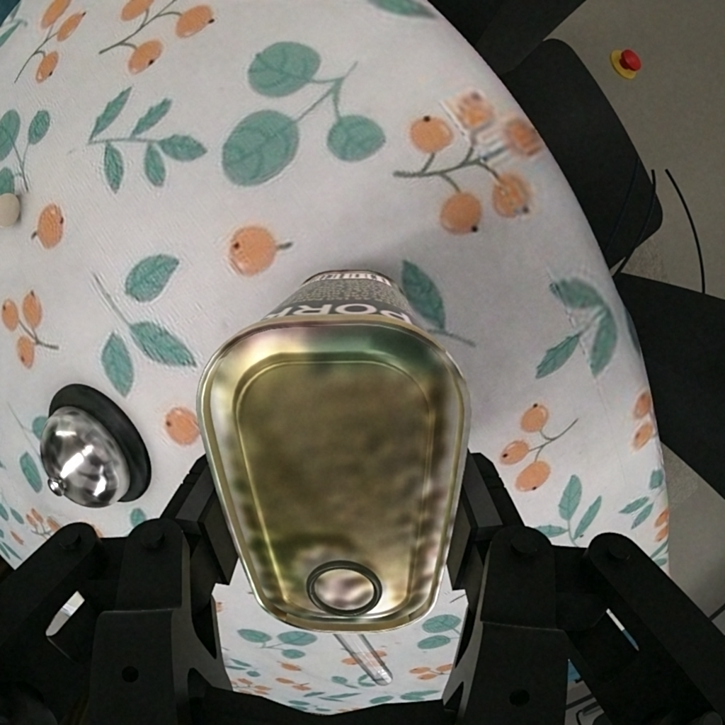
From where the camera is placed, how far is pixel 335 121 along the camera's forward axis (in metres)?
0.121

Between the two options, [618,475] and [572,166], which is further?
[572,166]

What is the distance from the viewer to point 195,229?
0.135 m

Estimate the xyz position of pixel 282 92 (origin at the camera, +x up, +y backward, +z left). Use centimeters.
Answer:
(11.3, -11.6, 3.4)

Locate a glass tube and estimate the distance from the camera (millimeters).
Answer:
[355,648], 217 millimeters

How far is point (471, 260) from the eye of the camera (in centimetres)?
14.0

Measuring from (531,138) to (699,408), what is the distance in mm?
308

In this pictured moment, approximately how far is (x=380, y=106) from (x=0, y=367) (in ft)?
0.947

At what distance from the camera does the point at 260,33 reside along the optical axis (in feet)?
0.342

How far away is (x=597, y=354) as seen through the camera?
6.08 inches

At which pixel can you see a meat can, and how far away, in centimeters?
(294, 434), 6.5 centimeters

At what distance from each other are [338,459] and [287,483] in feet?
0.042

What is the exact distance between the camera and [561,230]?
0.442 feet

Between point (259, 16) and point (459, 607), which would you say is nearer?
point (259, 16)

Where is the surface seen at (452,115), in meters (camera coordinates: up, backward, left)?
(0.103, -0.119, -0.038)

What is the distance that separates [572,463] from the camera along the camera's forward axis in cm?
17.7

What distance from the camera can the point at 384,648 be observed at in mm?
252

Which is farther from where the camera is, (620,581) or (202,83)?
(202,83)

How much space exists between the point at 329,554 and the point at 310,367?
4.9 cm
